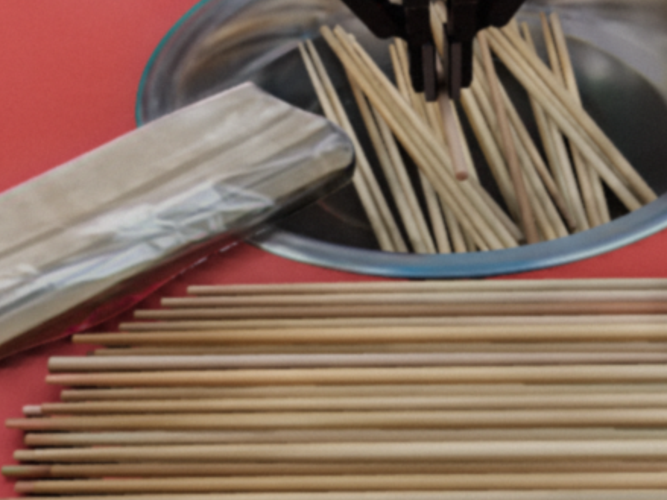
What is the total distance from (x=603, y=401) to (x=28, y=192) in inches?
12.64

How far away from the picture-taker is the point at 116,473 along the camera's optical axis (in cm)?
49.3

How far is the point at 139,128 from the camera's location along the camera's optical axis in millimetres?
667

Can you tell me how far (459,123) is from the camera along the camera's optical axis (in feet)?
2.461

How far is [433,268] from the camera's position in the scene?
1.888 ft

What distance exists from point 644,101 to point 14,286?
41.6 cm

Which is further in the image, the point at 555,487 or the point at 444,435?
the point at 444,435

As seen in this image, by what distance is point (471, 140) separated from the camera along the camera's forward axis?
0.749m

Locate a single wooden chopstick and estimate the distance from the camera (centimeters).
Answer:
[497, 94], 74.7 centimeters

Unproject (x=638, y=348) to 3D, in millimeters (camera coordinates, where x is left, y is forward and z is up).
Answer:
(-129, 511, -41)

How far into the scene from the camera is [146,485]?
0.478 m

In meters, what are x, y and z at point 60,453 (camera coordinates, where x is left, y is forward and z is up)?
(0.112, 0.496, -0.083)

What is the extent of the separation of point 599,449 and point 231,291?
18.9cm

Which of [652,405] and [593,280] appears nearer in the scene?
[652,405]

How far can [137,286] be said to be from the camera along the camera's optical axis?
1.869ft

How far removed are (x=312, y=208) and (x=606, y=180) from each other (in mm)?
172

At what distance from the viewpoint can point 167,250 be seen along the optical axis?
575 mm
